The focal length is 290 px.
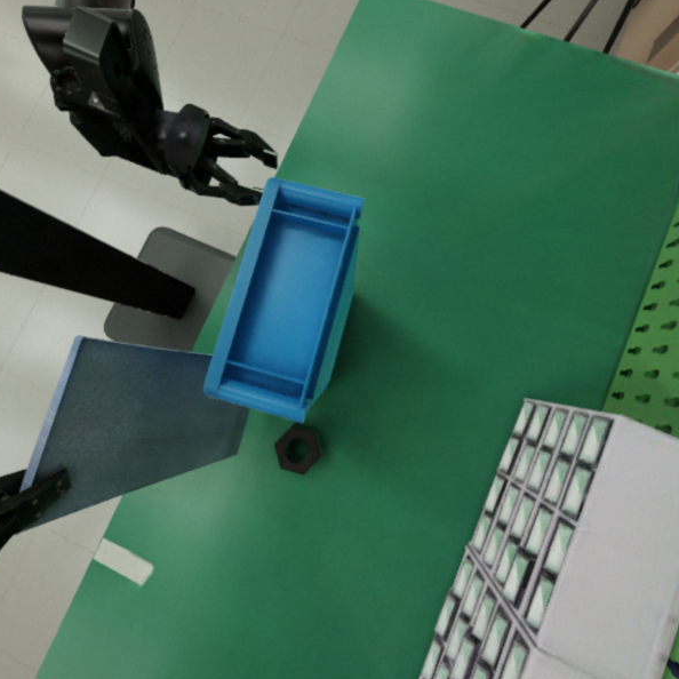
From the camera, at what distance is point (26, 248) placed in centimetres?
61.6

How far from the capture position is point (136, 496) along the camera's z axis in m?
0.641

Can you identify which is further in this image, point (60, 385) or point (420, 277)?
point (420, 277)

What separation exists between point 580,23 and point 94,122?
1.458 metres

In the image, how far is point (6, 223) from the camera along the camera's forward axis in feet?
1.856

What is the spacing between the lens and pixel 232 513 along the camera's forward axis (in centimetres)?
63.4

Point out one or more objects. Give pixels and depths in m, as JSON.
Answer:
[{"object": "tripod", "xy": [628, 7], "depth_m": 0.902}, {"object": "white drawer cabinet", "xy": [577, 508], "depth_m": 0.424}, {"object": "blue bin", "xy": [304, 236], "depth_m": 0.307}, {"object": "black hexagonal nut", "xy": [294, 431], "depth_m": 0.598}]

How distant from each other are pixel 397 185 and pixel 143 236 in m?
1.537

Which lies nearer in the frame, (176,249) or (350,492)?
(350,492)

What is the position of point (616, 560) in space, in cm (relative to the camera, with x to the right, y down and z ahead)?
(37.1, 29.7, 40.6)

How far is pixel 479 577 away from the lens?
0.538m

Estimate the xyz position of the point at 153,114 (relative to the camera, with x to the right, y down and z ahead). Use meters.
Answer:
(-0.226, -0.272, 0.342)

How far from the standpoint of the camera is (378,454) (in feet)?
2.100

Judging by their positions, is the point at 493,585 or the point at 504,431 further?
the point at 504,431

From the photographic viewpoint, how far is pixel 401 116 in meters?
0.706

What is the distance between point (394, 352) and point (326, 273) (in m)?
0.392

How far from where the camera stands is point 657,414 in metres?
0.528

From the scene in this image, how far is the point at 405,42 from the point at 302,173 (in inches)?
16.76
